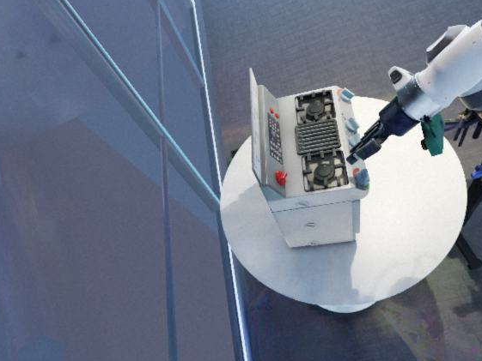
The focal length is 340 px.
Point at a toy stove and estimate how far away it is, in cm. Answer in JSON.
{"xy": [302, 129], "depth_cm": 98.5}
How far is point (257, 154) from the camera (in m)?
0.854
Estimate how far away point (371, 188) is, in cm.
124.6
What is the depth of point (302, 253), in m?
1.207
